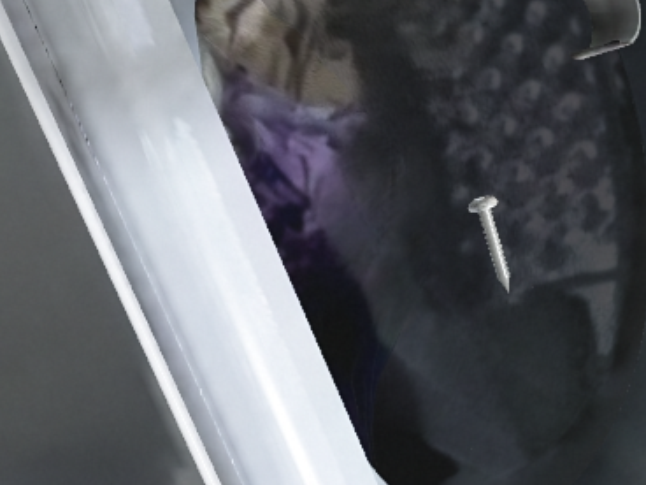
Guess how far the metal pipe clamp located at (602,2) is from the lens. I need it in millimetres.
About 499 mm.
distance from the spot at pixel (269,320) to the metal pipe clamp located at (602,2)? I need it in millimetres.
About 185 mm.
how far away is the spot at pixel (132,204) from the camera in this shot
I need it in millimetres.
About 367 mm.
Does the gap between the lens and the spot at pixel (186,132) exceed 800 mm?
Nope.
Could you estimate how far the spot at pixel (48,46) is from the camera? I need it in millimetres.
About 360 mm.
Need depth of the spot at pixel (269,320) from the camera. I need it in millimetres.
About 381 mm.
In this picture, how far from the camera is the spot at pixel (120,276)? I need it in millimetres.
About 376 mm.
